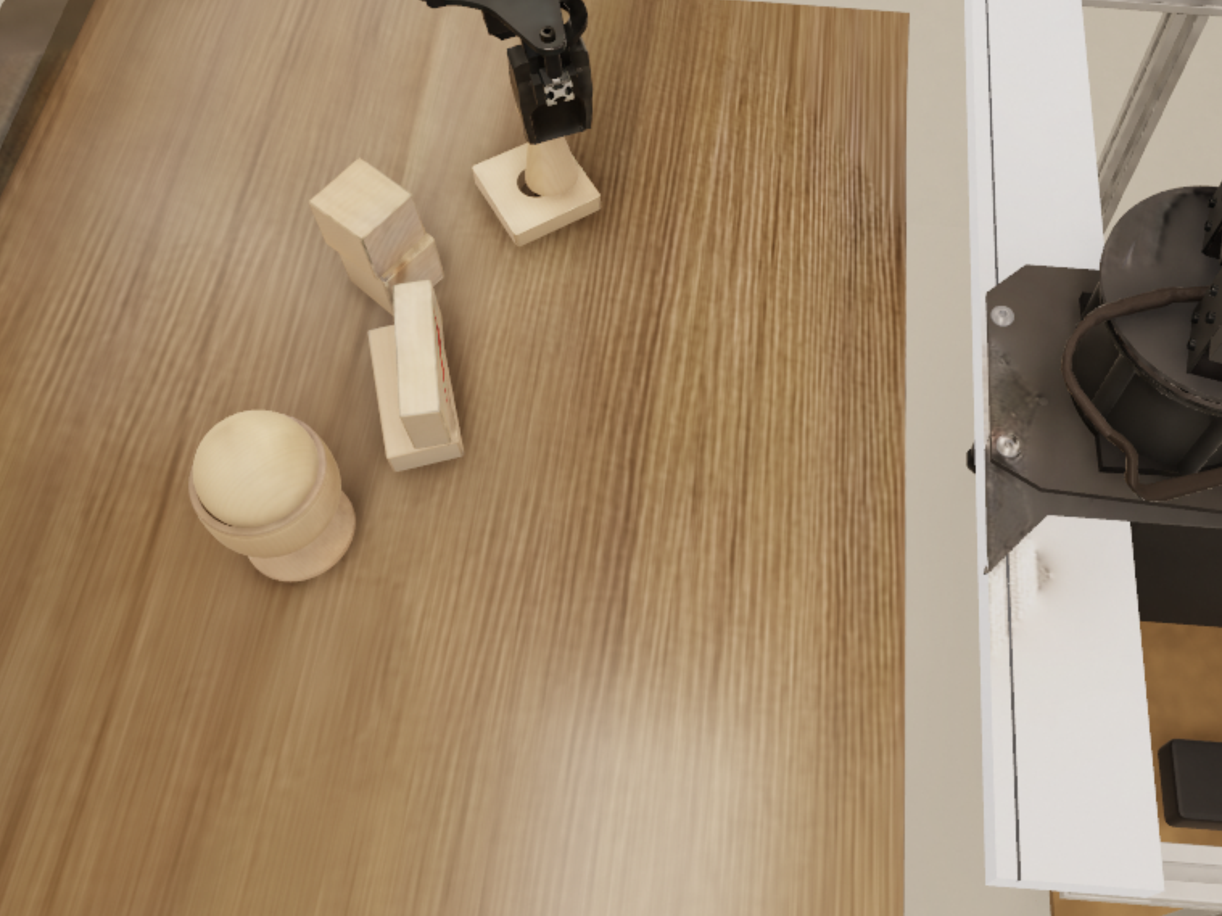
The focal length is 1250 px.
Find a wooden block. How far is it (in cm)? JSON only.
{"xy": [416, 298], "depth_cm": 49.8}
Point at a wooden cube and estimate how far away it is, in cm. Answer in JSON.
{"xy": [369, 224], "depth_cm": 49.7}
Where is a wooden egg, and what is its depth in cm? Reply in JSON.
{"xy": [245, 454], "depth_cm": 42.2}
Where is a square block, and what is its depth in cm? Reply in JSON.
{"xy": [512, 203], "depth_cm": 56.5}
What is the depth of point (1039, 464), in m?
0.525
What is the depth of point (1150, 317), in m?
0.474
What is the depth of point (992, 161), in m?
0.621
